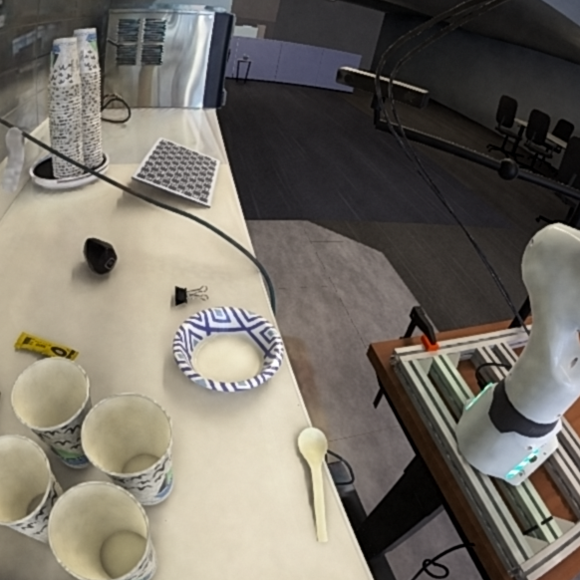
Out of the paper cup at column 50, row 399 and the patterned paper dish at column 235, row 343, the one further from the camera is the patterned paper dish.
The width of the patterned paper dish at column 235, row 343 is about 14.8 centimeters.
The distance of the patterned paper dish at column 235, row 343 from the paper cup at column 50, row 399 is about 28.0 centimeters.
